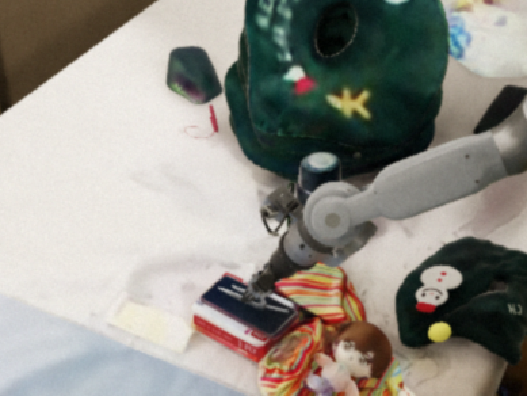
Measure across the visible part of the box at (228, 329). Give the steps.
Actual span ≈ 16.0 cm
Edges: (189, 313), (272, 348)
Span in pixels = sqrt((272 - 189)^2 + (348 - 313)^2) = 90 px
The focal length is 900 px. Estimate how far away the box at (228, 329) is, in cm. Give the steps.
Distance from the camera = focal length * actual span / span in pixels = 900 * 16.0 / 90 = 160.0 cm
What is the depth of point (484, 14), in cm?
249.4
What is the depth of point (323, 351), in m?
1.51
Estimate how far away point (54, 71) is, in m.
2.81
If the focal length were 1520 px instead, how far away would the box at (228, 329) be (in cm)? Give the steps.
Distance from the camera = focal length * actual span / span in pixels = 1520 * 16.0 / 90 = 270.2 cm
